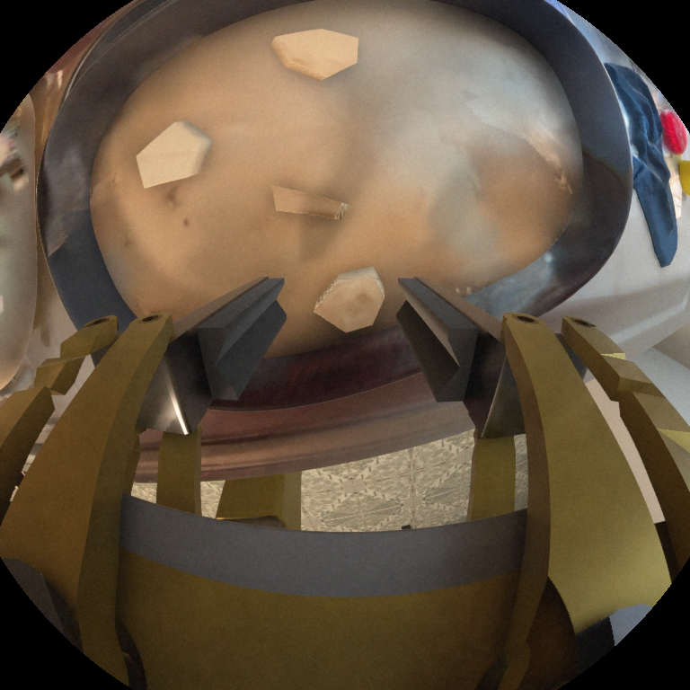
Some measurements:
the thick hexagonal chunk located at 347,298 distance from lens (metres): 0.143
the spot at 191,314 vs the spot at 430,482 nearer: spot at 191,314
the spot at 308,33 depth estimate (metres): 0.082
which nearer the spot at 422,170 or the spot at 330,74: spot at 330,74
the spot at 348,172 or the spot at 296,361 nearer camera: spot at 348,172
direct distance the spot at 348,172–the thick hexagonal chunk located at 347,298 (metres): 0.071
d(the spot at 422,170, the spot at 308,33) (metres): 0.108
